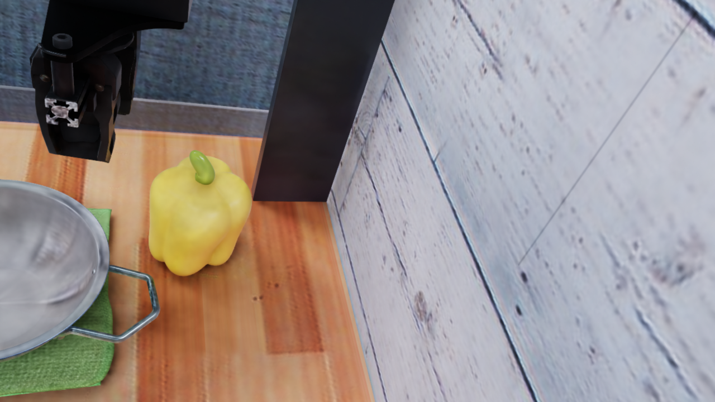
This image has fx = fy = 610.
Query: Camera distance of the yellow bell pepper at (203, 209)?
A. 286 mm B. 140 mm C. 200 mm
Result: A. 286 mm
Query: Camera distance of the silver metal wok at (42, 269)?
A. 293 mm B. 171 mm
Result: A. 293 mm
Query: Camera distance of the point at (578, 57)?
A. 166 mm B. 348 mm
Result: A. 166 mm
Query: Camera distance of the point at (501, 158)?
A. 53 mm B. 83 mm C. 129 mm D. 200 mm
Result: D. 200 mm
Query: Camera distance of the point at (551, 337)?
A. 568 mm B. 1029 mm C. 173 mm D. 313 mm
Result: C. 173 mm
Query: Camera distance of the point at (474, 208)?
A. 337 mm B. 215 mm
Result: B. 215 mm
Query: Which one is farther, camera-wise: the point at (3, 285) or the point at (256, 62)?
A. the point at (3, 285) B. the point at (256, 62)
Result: B. the point at (256, 62)
